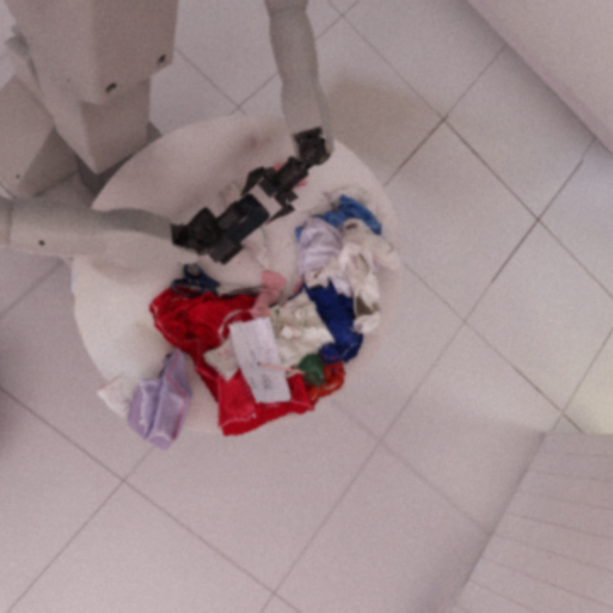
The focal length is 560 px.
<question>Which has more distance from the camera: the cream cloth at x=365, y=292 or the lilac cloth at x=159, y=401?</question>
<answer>the cream cloth</answer>
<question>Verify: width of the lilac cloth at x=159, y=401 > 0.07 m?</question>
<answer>yep</answer>
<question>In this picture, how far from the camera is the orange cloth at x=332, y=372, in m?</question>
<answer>1.49 m</answer>
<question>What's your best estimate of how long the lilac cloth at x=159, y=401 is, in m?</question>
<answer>0.22 m</answer>
